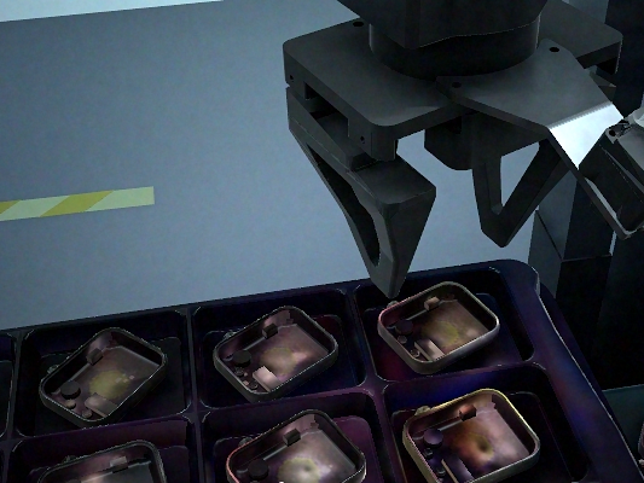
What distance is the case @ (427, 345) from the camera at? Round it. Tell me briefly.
About 40 centimetres from the camera.
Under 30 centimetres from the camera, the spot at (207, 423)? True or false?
false
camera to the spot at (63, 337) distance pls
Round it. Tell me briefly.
The depth is 41 centimetres.
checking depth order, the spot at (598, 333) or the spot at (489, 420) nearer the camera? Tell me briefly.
The spot at (489, 420) is closer to the camera.
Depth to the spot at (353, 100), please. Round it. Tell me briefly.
It's about 29 centimetres away.
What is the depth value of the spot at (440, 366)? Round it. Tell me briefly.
Somewhere near 39 centimetres.
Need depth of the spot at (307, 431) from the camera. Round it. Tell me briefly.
Depth: 37 centimetres.
